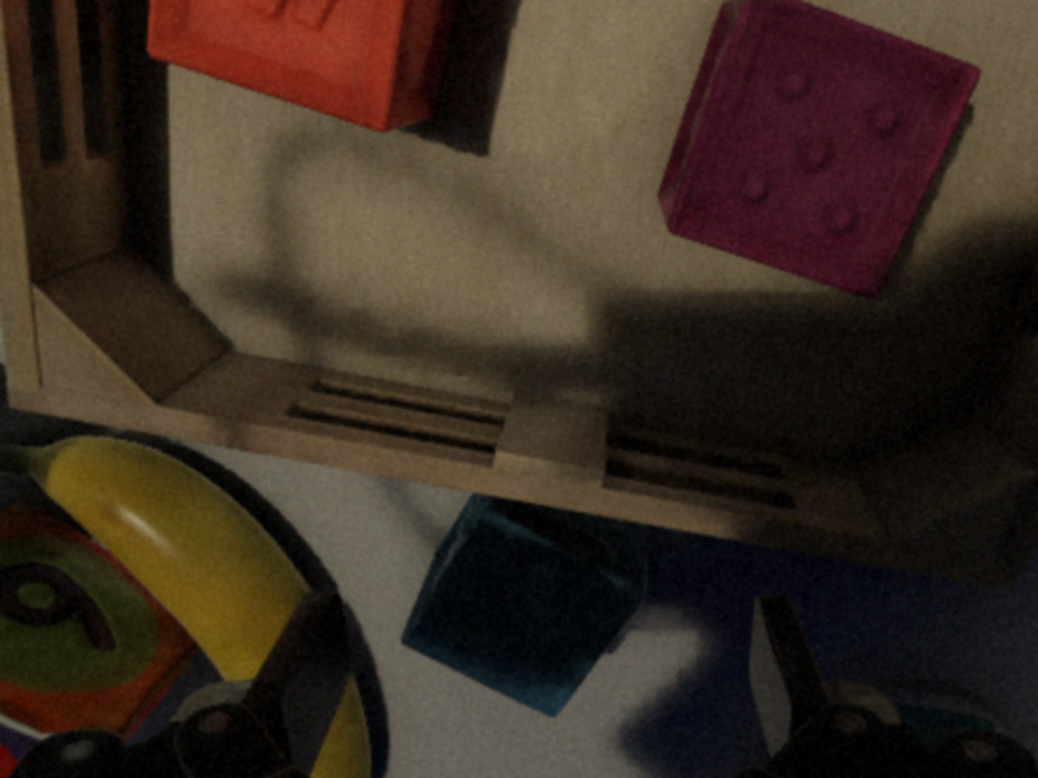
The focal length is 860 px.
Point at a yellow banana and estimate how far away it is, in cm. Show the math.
Pixel: (149, 490)
Edge pixels: (124, 563), (203, 477)
Size in the image = sqrt((203 - 124)^2 + (563 - 477)^2) = 117 px
Actual size ≈ 3.5 cm
Distance = focal length * actual size / size in the image = 860 * 3.5 / 117 = 25.7 cm
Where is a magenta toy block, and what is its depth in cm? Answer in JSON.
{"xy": [813, 111], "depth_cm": 19.2}
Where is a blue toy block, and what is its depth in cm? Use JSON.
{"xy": [529, 614], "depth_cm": 25.5}
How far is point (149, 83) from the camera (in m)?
0.236
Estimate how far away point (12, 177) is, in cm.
20.1
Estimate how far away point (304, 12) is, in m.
0.184
